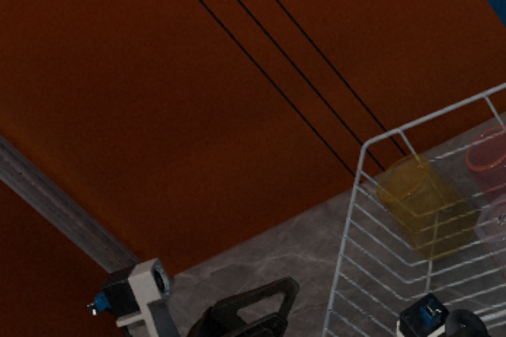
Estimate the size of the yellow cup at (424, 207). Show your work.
Real size ≈ 11.6 cm
Edge pixels: (386, 169), (463, 246)
Size in the image = √((463 − 386)² + (246 − 169)²) = 109 px
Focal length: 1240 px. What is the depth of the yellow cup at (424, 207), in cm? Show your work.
Depth = focal length × real size / size in the image = 1240 × 11.6 / 109 = 132.0 cm
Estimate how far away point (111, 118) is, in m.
1.54
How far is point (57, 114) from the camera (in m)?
1.54
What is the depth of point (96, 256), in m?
1.63
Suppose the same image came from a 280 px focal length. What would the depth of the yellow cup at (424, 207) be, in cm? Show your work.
Depth = focal length × real size / size in the image = 280 × 11.6 / 109 = 29.8 cm
